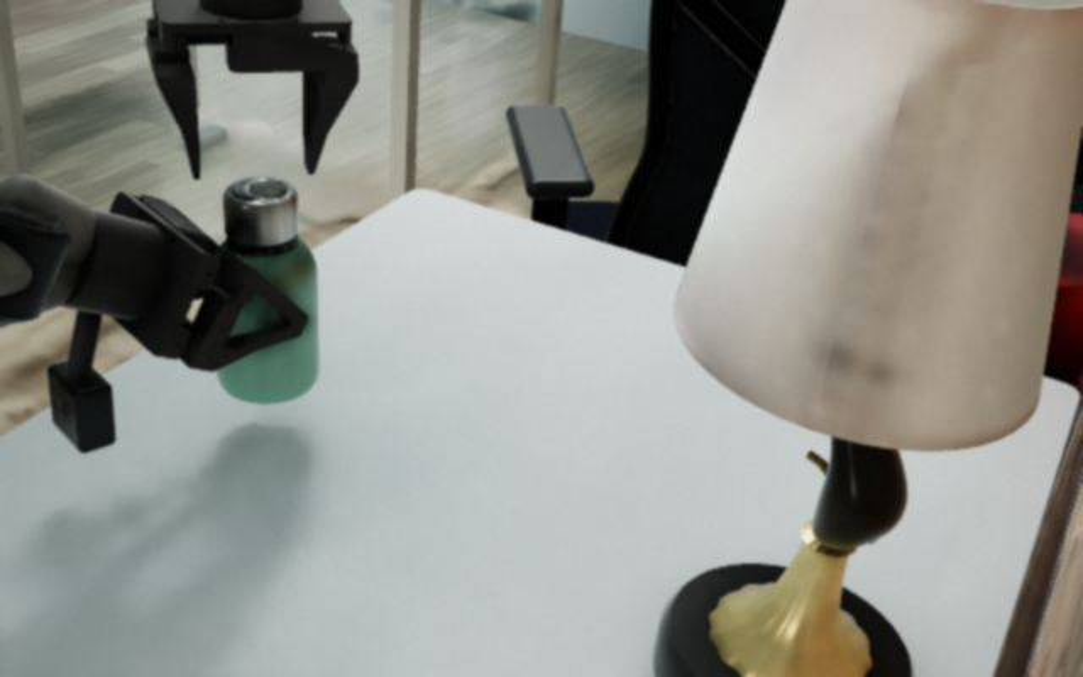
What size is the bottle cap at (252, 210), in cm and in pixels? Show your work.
True size ≈ 4.3 cm
Endpoints: (223, 210), (297, 210)
Apparent size = 297 − 223 = 74 px
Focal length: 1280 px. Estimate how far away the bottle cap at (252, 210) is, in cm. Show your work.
Distance from the camera = focal length × true size / apparent size = 1280 × 4.3 / 74 = 74.4 cm
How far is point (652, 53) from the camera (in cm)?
131.0
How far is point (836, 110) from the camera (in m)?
0.479
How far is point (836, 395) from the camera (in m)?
0.508
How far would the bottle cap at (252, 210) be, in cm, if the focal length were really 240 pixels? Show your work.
Distance from the camera = focal length × true size / apparent size = 240 × 4.3 / 74 = 13.9 cm
